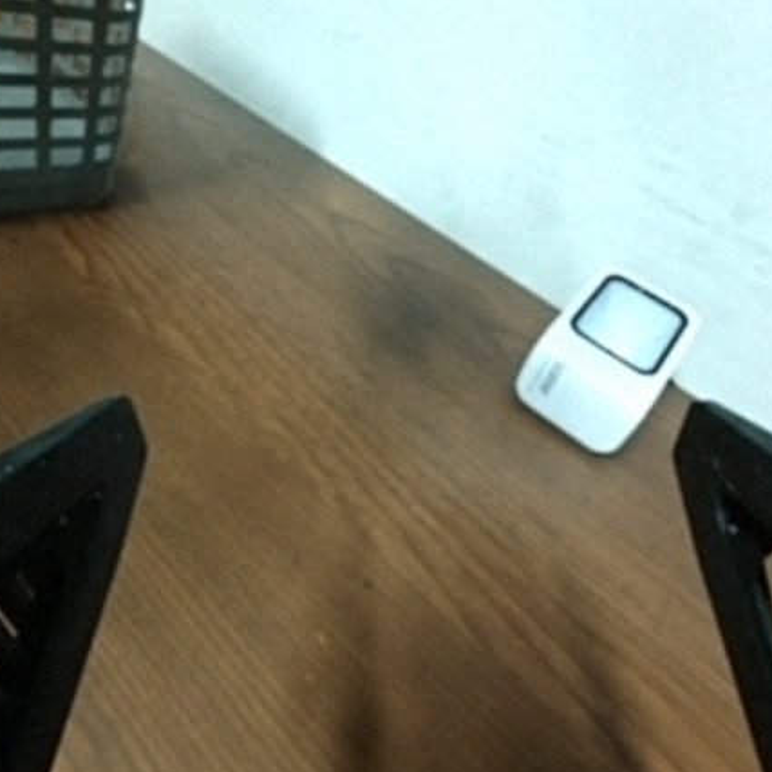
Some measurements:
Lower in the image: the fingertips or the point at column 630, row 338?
the fingertips
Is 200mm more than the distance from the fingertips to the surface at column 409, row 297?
no
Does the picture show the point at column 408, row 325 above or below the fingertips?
above
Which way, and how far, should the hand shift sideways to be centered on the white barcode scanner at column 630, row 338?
166mm to the right
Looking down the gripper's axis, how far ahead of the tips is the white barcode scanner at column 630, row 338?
~285mm
